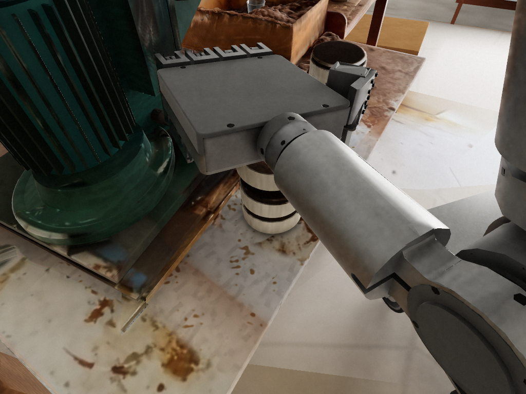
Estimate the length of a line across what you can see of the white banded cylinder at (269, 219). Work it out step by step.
True size ≈ 8.1 cm
Edge pixels: (243, 214), (295, 224)
Apparent size = √((295 - 243)² + (224 - 214)²) = 53 px
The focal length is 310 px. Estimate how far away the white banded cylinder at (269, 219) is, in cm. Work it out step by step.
Depth = focal length · true size / apparent size = 310 · 8.1 / 53 = 47.4 cm
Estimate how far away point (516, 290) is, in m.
0.105
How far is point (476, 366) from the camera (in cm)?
11.4
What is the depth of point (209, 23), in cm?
80.1
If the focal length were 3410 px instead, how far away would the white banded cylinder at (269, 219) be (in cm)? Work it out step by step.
Depth = focal length · true size / apparent size = 3410 · 8.1 / 53 = 521.2 cm
